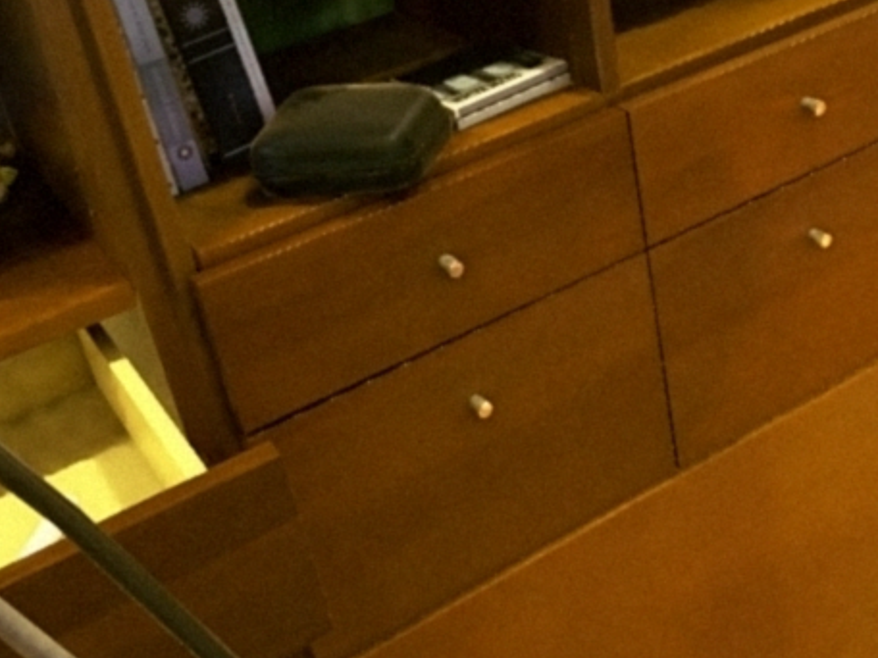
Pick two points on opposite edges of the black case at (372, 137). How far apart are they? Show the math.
Actual size ≈ 14.2 cm
Edge pixels: (252, 145), (452, 132)
Size in the image = sqrt((452 - 252)^2 + (145 - 132)^2) = 200 px
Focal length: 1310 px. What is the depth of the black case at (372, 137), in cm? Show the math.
Distance = focal length * actual size / size in the image = 1310 * 14.2 / 200 = 93.0 cm
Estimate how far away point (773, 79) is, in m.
1.072
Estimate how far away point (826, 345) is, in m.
1.211
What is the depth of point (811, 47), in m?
1.084
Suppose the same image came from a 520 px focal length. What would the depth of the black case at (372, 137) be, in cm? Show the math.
Distance = focal length * actual size / size in the image = 520 * 14.2 / 200 = 36.9 cm
